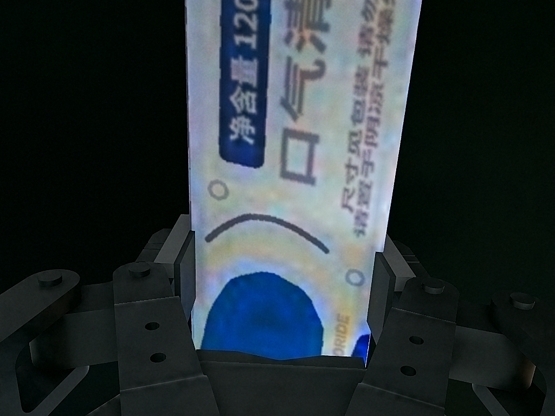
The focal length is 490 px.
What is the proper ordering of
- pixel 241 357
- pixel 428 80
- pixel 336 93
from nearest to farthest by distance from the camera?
1. pixel 241 357
2. pixel 336 93
3. pixel 428 80

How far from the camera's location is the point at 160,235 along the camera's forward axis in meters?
0.15

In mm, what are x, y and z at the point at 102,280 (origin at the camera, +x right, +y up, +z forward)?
(-79, -32, 220)

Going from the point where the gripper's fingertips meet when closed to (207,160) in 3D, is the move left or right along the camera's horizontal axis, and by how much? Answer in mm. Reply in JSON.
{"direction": "left", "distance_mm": 20}

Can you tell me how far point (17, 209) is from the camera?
0.21 m

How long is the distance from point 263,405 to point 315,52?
3.19 inches

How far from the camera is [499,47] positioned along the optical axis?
165 mm

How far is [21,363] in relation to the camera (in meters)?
0.24

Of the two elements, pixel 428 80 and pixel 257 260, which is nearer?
pixel 257 260

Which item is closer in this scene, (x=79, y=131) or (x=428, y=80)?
(x=428, y=80)

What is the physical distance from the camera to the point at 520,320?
10.2 centimetres

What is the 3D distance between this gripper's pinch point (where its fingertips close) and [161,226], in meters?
0.07

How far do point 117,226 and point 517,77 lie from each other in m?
0.16

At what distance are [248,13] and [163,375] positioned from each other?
0.09 metres

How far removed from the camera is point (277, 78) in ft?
0.40

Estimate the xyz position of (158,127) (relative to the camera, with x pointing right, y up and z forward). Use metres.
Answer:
(-0.047, 0.032, 0.193)

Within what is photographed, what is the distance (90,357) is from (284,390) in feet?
0.17

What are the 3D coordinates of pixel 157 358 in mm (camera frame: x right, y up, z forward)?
(-19, -24, 79)

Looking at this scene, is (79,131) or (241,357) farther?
(79,131)

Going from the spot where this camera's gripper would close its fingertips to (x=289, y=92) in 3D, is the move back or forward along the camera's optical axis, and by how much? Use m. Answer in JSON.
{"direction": "back", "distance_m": 0.033}

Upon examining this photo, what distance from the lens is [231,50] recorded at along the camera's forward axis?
122 mm

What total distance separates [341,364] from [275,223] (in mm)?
54

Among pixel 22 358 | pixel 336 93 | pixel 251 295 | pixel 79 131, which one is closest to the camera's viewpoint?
pixel 336 93

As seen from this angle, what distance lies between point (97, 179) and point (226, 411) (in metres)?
0.15

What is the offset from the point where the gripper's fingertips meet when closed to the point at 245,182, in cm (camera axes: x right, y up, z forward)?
(-1.0, 2.1, -2.3)

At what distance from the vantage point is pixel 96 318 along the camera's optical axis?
108 mm

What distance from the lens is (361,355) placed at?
5.71 inches
